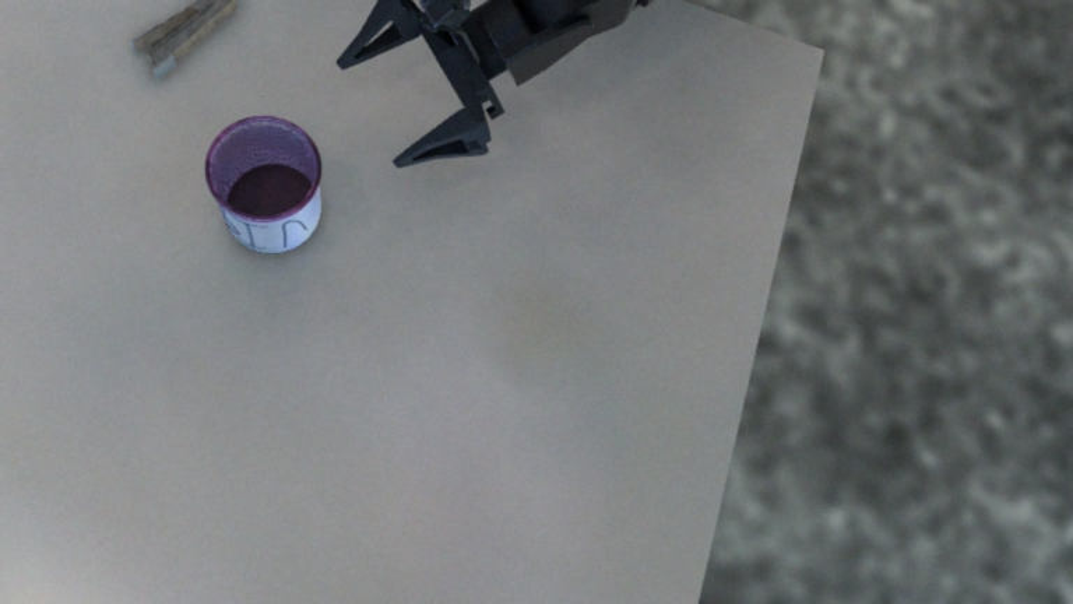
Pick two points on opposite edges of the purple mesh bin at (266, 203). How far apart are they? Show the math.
Physical size ≈ 8.5 cm
Edge pixels: (208, 185), (318, 185)
Apparent size = 318 − 208 = 110 px
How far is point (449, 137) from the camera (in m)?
0.921
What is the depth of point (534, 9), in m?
0.933
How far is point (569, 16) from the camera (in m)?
0.927
